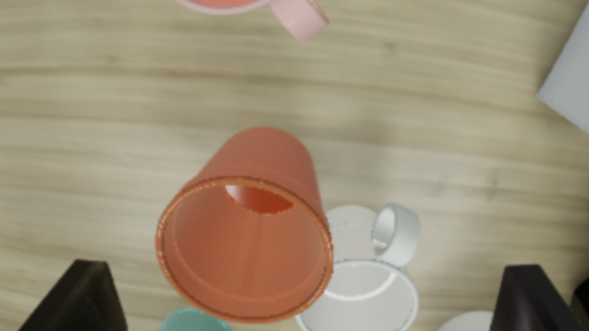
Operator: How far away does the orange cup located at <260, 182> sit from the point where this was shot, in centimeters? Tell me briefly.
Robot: The camera sees the orange cup located at <260, 182> at a depth of 15.9cm.
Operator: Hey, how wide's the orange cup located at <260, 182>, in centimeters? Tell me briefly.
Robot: Edge to edge, the orange cup located at <260, 182> spans 8.4cm.
